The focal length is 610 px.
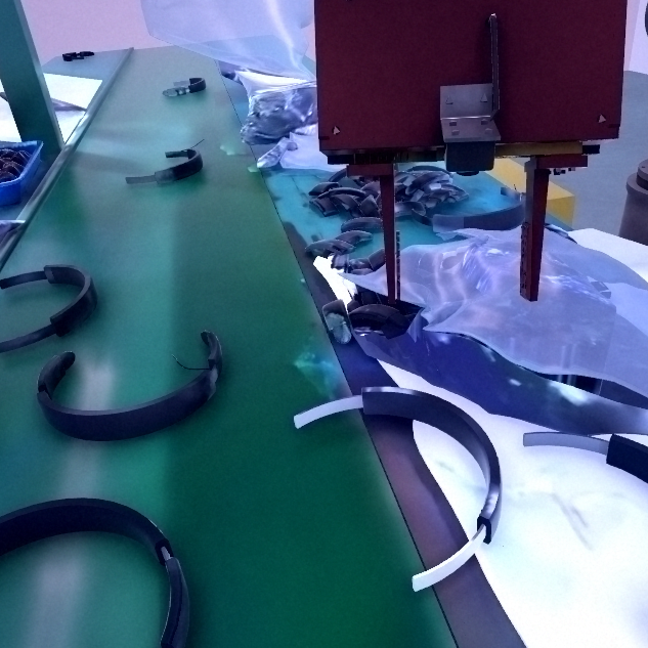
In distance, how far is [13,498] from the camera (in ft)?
1.558

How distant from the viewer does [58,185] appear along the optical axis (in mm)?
1198

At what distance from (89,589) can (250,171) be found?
908mm

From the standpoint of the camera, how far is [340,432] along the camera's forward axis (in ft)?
1.663

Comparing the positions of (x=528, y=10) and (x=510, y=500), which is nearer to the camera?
(x=528, y=10)

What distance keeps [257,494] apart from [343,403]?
104 millimetres

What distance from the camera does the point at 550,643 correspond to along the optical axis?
13.11 inches

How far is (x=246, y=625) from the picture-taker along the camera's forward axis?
365 mm

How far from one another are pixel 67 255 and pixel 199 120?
2.805 ft

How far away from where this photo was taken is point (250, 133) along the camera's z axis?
4.114 ft

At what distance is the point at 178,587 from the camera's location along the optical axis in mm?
364

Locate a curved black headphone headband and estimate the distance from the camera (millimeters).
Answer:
[199, 390], 541 millimeters

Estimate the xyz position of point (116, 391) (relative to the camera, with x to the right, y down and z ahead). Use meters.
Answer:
(-0.199, 0.065, 0.585)

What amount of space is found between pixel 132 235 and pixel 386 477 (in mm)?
635

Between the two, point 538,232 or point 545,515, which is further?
point 545,515

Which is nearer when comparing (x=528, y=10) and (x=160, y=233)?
(x=528, y=10)

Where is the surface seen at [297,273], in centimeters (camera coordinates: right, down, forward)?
(-3.4, -6.4, 77.2)

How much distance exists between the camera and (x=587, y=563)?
0.373m
